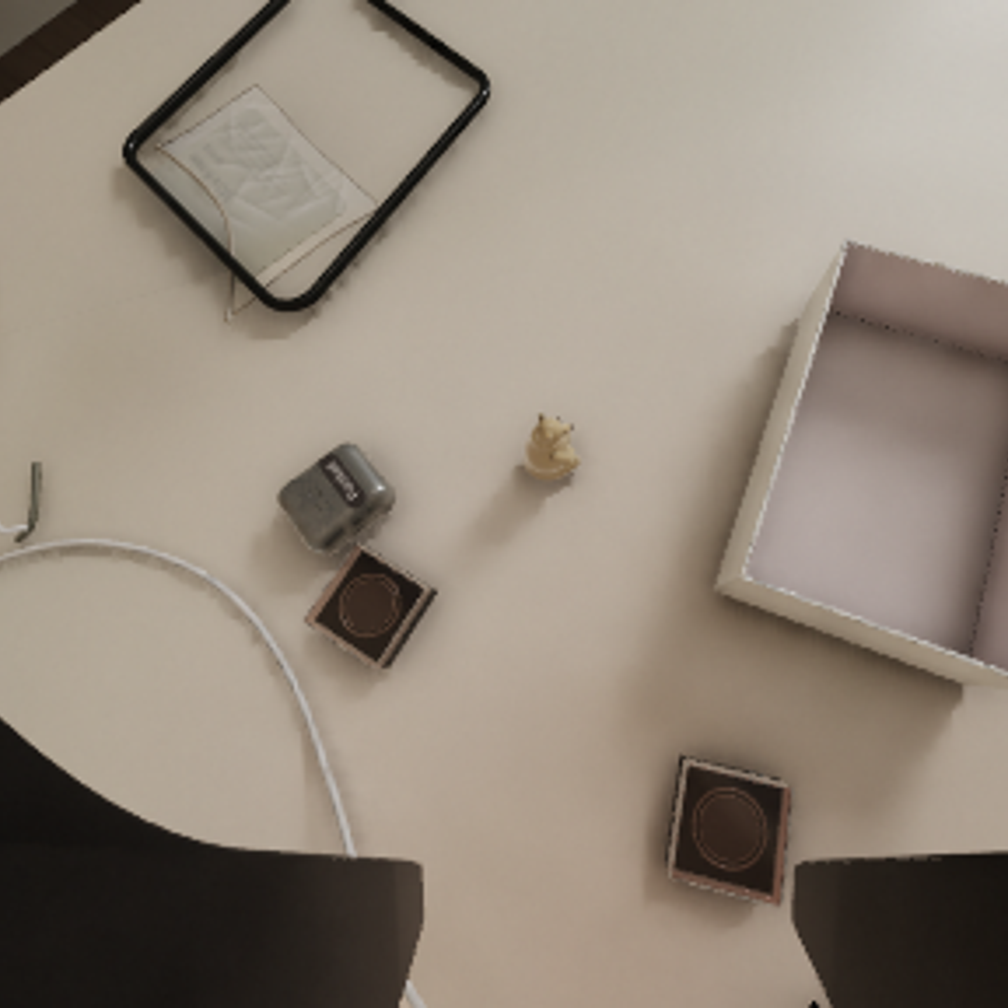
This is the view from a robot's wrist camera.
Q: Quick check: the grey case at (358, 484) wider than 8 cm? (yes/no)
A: no
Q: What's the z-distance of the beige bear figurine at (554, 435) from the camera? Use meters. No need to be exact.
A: ~0.23 m
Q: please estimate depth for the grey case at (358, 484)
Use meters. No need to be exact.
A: ~0.25 m
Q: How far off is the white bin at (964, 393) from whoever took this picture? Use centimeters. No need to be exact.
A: ~26 cm
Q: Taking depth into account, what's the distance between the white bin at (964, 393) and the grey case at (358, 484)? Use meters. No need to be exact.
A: ~0.30 m
